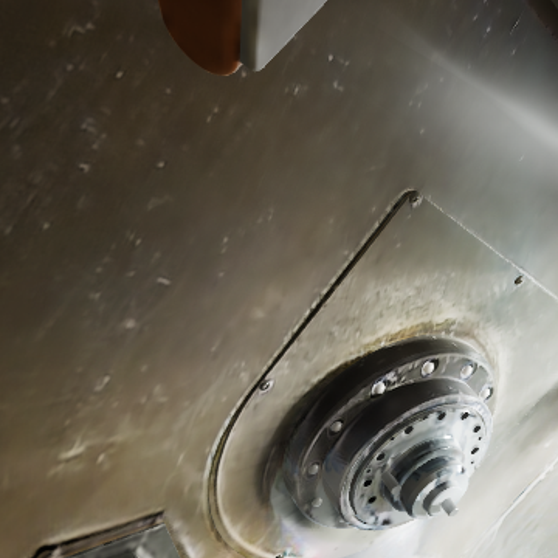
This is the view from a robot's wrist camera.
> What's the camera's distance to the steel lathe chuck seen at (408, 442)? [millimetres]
559 millimetres
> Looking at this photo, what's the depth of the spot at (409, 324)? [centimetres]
56.4 centimetres
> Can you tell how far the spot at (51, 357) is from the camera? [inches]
17.6 inches
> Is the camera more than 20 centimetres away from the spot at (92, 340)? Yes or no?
Yes
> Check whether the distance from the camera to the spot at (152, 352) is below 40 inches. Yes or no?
Yes
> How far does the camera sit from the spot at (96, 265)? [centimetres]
42.8 centimetres
